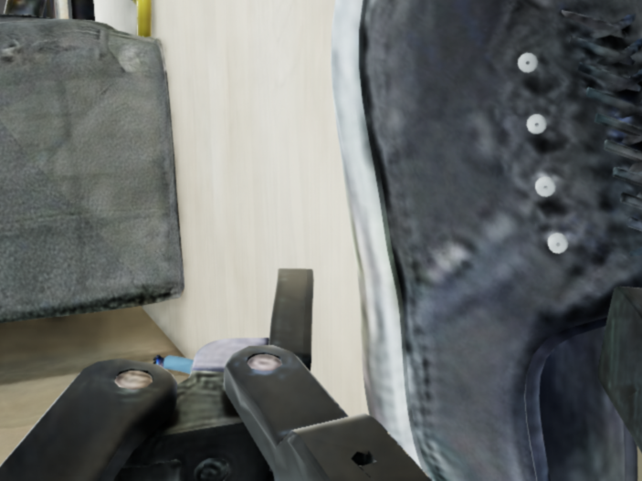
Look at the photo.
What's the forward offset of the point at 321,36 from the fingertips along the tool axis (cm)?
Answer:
27.8 cm
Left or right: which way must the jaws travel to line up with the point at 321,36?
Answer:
left
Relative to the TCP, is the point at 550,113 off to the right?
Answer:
yes
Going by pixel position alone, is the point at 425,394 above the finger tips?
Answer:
no
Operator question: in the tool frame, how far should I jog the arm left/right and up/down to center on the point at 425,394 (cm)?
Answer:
right: 0.5 cm, down: 6.0 cm
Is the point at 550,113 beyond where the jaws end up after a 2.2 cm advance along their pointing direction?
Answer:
yes
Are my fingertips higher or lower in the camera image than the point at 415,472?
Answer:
higher
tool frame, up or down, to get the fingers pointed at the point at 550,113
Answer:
up
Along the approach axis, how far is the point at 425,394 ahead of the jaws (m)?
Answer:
0.062 m
